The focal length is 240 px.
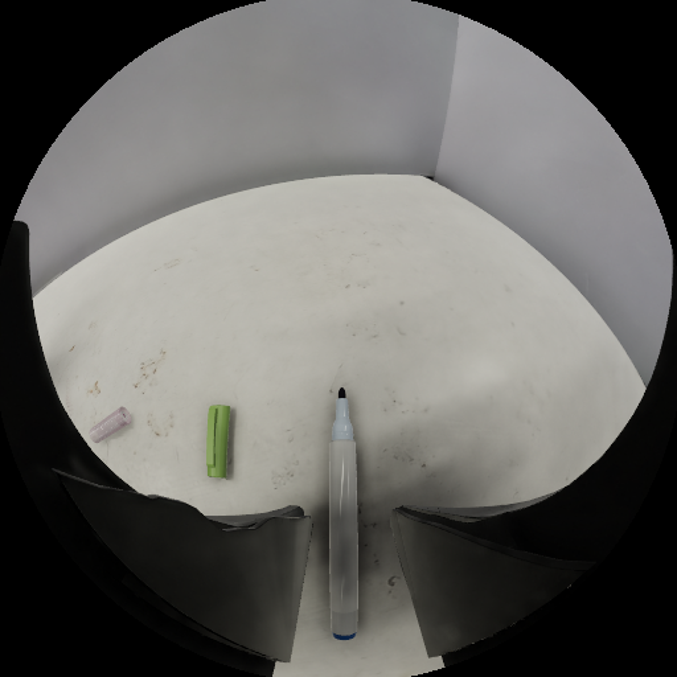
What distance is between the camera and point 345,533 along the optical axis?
0.265 feet

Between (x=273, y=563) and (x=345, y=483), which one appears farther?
(x=345, y=483)

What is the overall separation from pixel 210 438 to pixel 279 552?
8.2 centimetres

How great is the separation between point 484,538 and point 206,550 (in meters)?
0.044

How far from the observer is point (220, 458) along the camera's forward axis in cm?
10.1

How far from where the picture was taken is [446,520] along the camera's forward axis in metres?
0.041

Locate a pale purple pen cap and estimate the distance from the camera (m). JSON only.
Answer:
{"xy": [97, 434], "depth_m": 0.094}

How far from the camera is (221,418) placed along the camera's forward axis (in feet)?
0.371

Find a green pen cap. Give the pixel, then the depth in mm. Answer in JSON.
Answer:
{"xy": [216, 440], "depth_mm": 105}

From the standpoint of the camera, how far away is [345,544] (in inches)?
3.05

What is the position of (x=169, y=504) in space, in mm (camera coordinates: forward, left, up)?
(14, 15, -15)

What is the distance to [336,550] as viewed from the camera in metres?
0.076

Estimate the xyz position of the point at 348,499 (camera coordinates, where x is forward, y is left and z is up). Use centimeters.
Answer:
(9.1, -0.4, -7.3)

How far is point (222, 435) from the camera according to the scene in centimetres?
10.9

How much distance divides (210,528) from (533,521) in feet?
0.144

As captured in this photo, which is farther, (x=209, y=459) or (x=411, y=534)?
(x=209, y=459)

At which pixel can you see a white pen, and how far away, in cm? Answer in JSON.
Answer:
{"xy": [341, 438], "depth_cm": 11.0}

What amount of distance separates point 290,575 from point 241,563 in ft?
0.115

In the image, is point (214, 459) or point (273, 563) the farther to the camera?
point (214, 459)

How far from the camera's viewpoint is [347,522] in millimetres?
84
